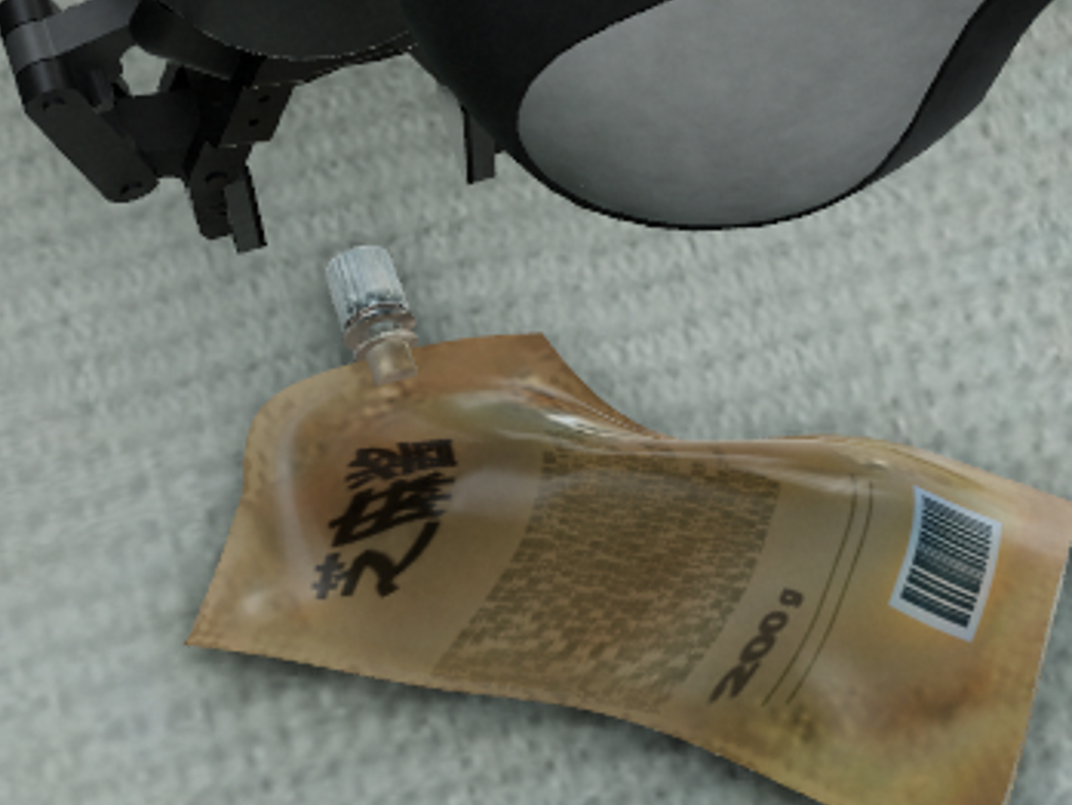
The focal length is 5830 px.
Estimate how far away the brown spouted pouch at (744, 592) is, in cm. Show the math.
Real size ≈ 18.5 cm
Endpoints: (246, 456), (1040, 674)
Apparent size = √((1040 − 246)² + (674 − 456)²) = 823 px
Depth = focal length × real size / apparent size = 5830 × 18.5 / 823 = 131.1 cm
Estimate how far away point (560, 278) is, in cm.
134.2
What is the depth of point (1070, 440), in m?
1.315
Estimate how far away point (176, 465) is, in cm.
132.9
